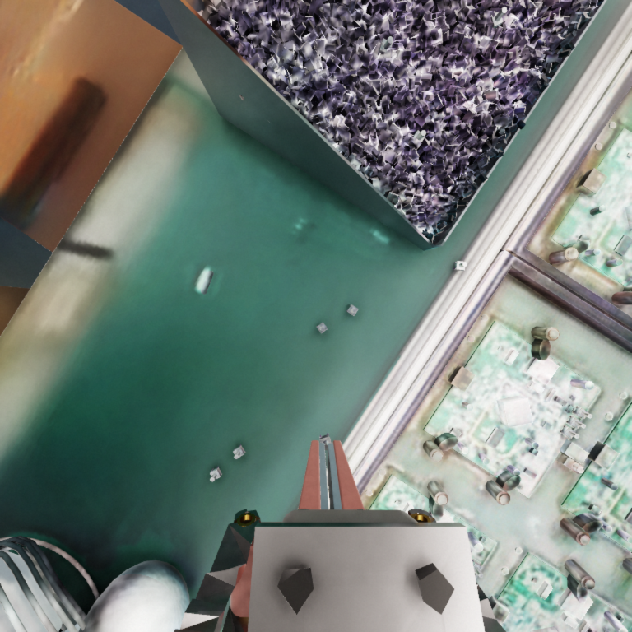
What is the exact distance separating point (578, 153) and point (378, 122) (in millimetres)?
152

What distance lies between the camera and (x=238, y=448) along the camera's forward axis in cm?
20.7

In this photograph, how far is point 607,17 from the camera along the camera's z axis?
20.7 centimetres

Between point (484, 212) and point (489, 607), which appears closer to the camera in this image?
point (489, 607)

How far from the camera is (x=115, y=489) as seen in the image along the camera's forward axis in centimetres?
21.2

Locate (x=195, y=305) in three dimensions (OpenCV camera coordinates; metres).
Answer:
(-0.091, -0.008, 0.211)

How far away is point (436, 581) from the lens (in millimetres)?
32

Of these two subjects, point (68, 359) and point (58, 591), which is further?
point (68, 359)

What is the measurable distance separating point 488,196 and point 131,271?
27.4 cm

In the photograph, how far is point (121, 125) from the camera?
42.1 centimetres

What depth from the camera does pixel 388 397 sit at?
211mm

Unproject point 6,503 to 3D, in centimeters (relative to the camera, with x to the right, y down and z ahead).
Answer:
(-23.5, 14.2, 21.3)

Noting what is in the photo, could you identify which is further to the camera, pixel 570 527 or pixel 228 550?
pixel 570 527

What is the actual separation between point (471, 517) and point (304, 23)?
346 mm

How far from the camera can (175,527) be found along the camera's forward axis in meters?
0.21

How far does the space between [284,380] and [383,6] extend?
23.8 cm

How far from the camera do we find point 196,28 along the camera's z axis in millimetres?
132

